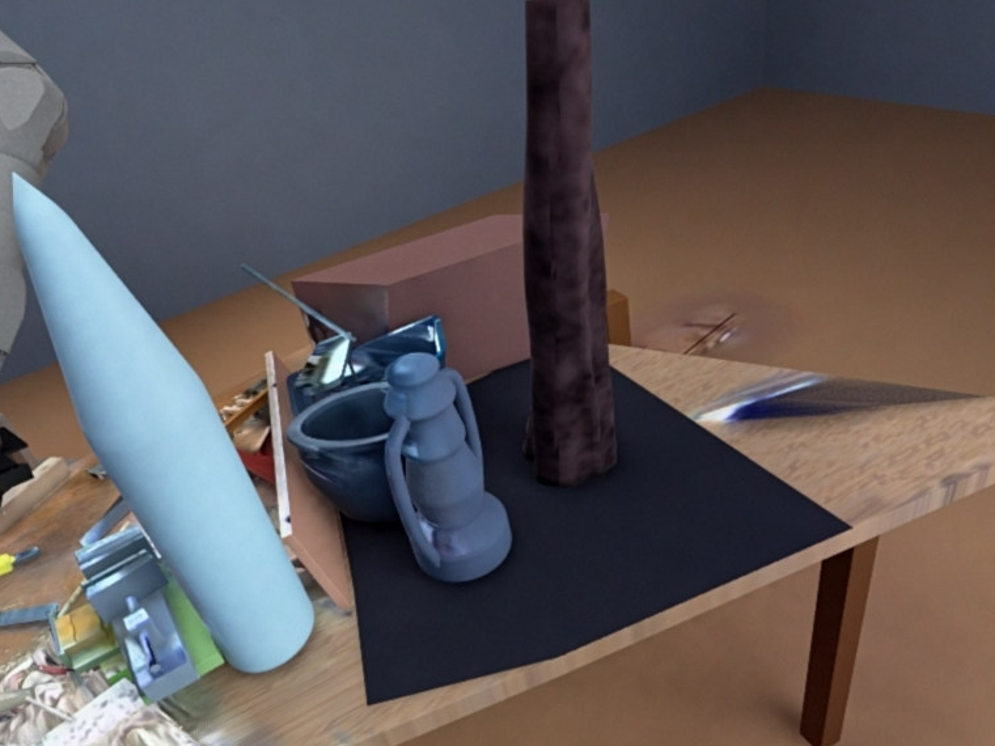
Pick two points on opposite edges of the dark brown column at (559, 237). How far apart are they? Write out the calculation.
Actual span ≈ 8.0 cm
Edge pixels: (522, 239), (601, 235)
Apparent span = √((601 − 522)² + (239 − 235)²) = 79 px
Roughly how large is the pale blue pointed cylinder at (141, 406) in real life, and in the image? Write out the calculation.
Actual span ≈ 50.7 cm
Edge pixels: (13, 207), (298, 651)
Apparent span = √((298 − 13)² + (651 − 207)²) = 528 px
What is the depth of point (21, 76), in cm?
104.4
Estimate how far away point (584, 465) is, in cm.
91.5
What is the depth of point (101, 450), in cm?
61.5
